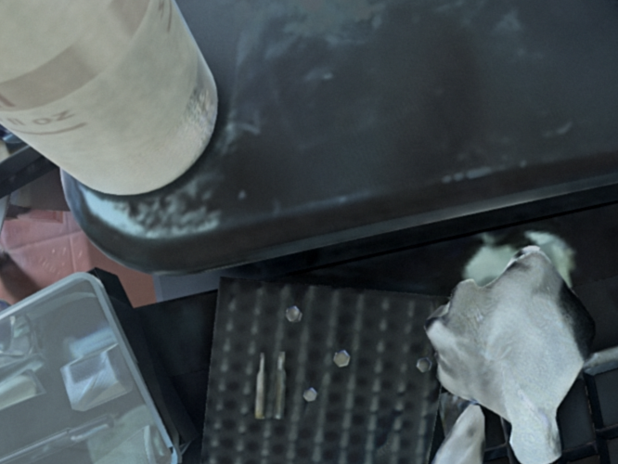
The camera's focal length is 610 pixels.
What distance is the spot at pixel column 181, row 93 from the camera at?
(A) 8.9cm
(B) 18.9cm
B

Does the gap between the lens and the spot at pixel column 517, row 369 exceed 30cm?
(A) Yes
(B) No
B

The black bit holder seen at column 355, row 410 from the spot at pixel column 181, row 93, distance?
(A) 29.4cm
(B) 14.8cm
B

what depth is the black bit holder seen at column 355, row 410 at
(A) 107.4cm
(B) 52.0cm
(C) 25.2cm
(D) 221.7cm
C

